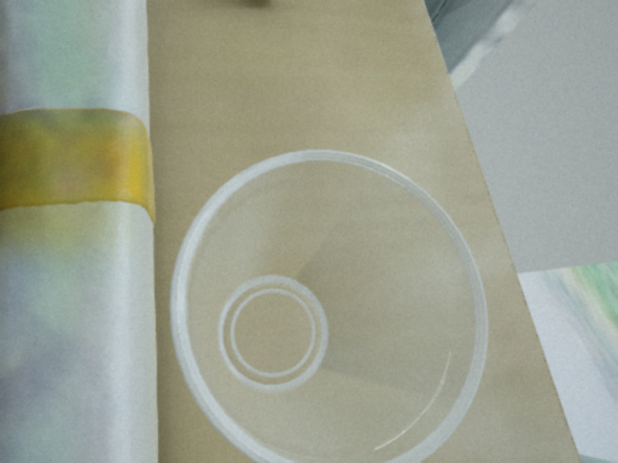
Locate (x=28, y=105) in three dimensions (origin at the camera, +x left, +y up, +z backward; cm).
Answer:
(11.0, 4.9, -14.8)

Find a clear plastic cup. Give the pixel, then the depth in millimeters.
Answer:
(319, 258), 187 millimeters

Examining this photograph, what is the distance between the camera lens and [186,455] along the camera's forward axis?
18.3cm

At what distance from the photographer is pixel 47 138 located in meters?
0.146

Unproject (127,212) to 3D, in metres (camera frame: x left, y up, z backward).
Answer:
(0.072, 0.007, -0.150)

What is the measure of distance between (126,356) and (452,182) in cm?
24.3

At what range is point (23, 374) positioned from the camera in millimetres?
125

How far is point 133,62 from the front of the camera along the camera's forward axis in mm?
169

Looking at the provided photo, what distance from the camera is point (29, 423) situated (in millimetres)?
122

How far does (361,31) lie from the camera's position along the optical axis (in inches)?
12.37

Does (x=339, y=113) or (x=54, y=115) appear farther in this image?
(x=339, y=113)

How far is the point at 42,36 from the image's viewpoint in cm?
15.5

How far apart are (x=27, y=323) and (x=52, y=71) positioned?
100 mm

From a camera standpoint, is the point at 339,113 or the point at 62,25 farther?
the point at 339,113

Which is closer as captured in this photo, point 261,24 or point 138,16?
point 138,16

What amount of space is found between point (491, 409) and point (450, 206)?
0.445 ft

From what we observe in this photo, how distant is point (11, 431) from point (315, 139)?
21.8cm

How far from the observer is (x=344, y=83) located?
0.290m
